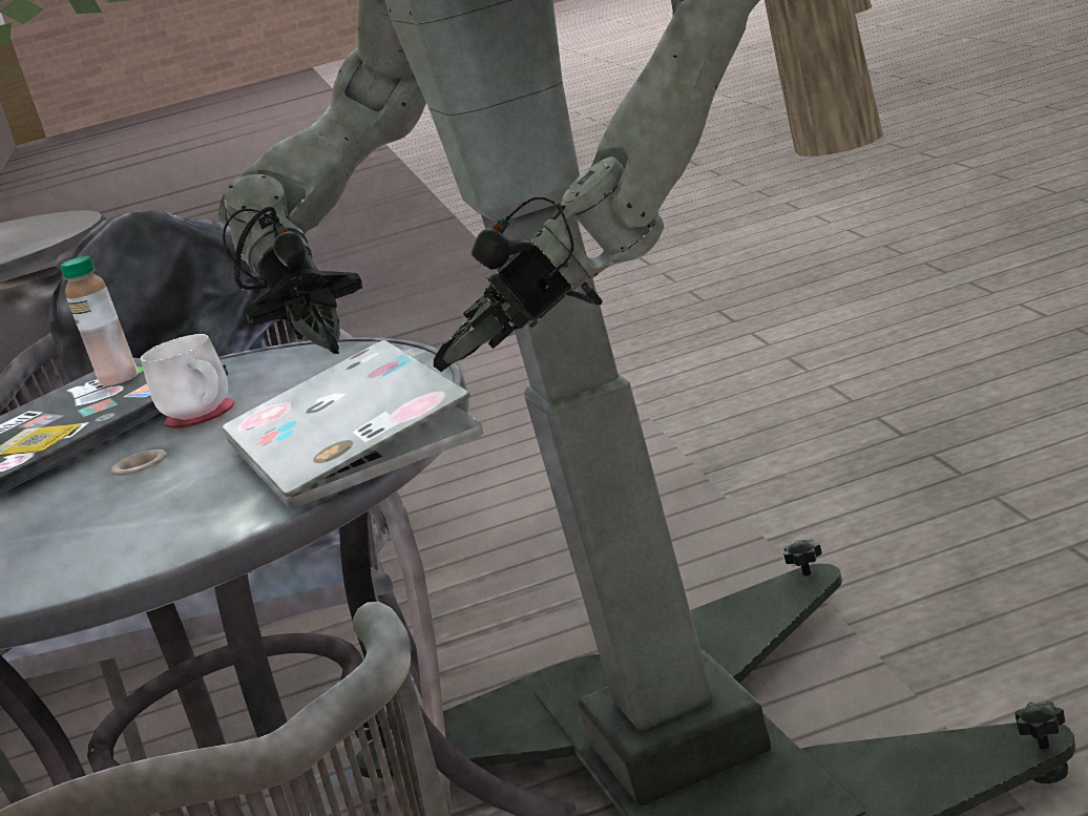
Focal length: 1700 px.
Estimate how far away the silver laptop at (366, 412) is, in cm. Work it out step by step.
True size ≈ 24.5 cm
Edges: (245, 460), (451, 380)
Size in the image = sqrt((451 - 245)^2 + (460 - 380)^2) = 221 px
Distance = focal length * true size / size in the image = 1700 * 24.5 / 221 = 188.5 cm
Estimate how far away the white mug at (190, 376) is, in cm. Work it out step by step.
True size ≈ 9.4 cm
Edges: (149, 390), (222, 366)
Size in the image = sqrt((222 - 149)^2 + (390 - 366)^2) = 77 px
Distance = focal length * true size / size in the image = 1700 * 9.4 / 77 = 207.5 cm
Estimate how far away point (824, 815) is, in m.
2.213
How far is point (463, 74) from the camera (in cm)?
198.5
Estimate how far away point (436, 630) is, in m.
3.170
